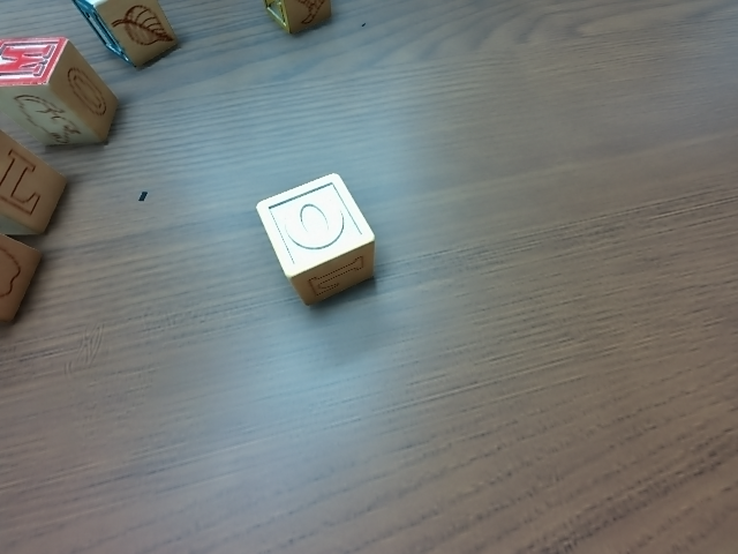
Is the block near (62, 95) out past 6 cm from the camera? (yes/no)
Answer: yes
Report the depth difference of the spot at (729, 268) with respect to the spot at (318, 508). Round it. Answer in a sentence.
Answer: Along the depth axis, the spot at (729, 268) lies beyond the spot at (318, 508) by 3 cm.
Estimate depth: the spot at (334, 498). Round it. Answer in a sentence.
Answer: From where the picture was taken, the spot at (334, 498) is about 9 cm away.
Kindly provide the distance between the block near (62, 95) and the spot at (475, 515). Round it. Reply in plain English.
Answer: Straight-line distance, the block near (62, 95) to the spot at (475, 515): 22 cm.
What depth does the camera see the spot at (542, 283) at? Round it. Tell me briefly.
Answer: The spot at (542, 283) sits 12 cm from the camera.
